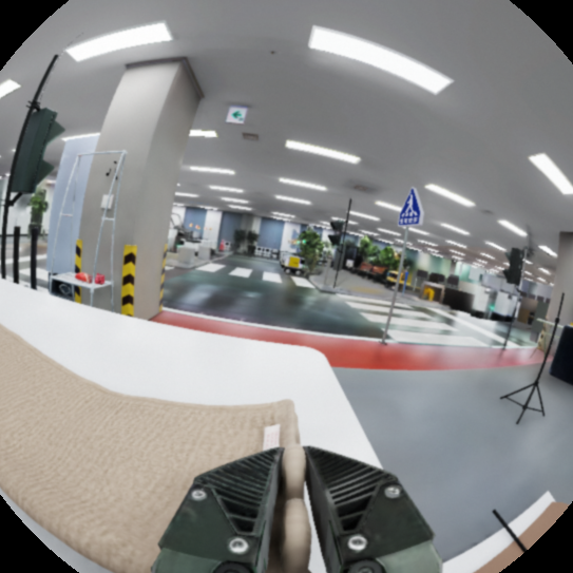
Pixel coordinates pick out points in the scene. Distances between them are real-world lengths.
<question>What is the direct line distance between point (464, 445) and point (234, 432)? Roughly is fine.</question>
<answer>172 cm.</answer>
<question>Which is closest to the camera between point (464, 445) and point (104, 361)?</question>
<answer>Point (104, 361).</answer>
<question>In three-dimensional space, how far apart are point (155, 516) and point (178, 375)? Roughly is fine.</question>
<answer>21 cm.</answer>
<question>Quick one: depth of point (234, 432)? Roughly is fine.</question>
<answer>16 cm.</answer>
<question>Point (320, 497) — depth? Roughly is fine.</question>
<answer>6 cm.</answer>
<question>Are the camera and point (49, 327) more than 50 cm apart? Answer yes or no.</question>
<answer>No.</answer>
